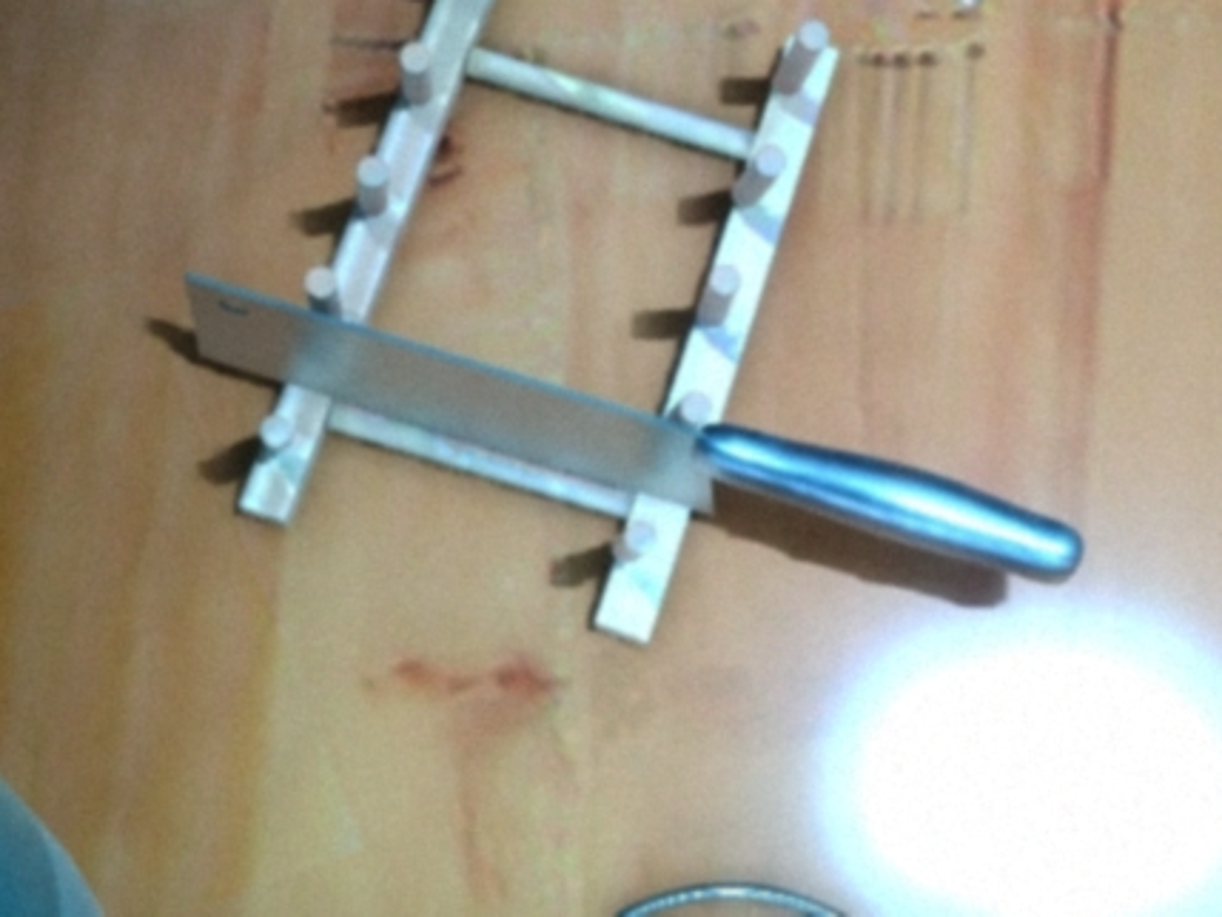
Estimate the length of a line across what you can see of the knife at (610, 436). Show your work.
Real size: about 29.2 cm
Edges: (194, 326), (1079, 561)
Apparent size = sqrt((1079 - 194)^2 + (561 - 326)^2) = 916 px
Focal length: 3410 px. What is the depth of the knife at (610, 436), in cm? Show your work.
Distance = focal length * real size / apparent size = 3410 * 29.2 / 916 = 108.7 cm
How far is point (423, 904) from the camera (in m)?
1.116
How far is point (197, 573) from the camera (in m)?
1.128
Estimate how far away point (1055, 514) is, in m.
1.154
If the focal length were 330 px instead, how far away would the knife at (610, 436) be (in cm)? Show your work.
Distance = focal length * real size / apparent size = 330 * 29.2 / 916 = 10.5 cm
